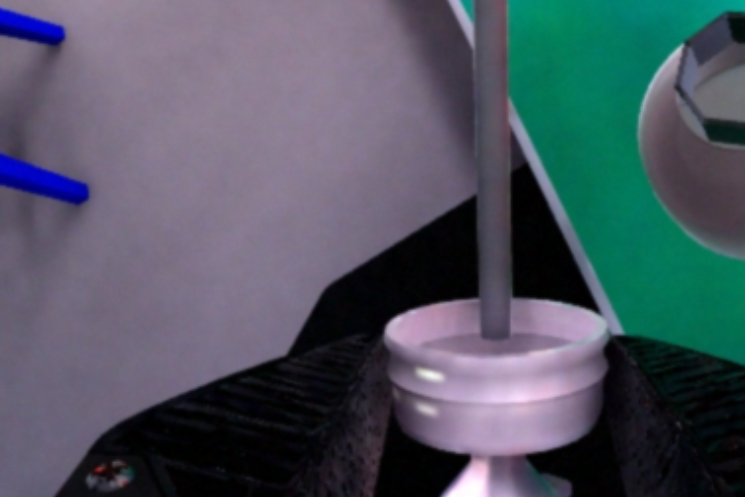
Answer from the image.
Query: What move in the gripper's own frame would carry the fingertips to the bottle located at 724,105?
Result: Right 0.077 metres, then up 0.021 metres, then forward 0.138 metres
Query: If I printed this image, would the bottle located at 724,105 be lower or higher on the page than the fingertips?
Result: Higher
